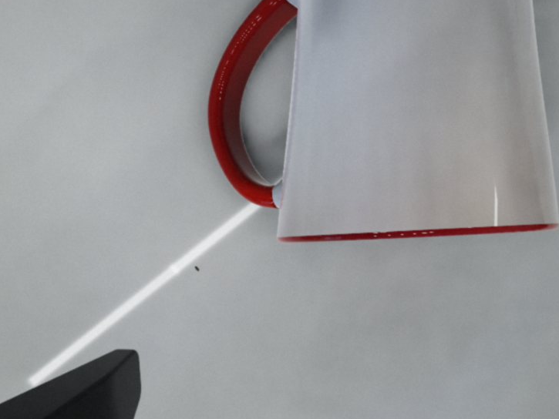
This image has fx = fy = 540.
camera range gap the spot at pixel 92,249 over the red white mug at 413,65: 90 mm
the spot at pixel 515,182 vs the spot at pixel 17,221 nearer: The spot at pixel 515,182
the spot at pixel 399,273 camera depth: 227 mm
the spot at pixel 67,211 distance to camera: 238 mm
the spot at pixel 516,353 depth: 224 mm
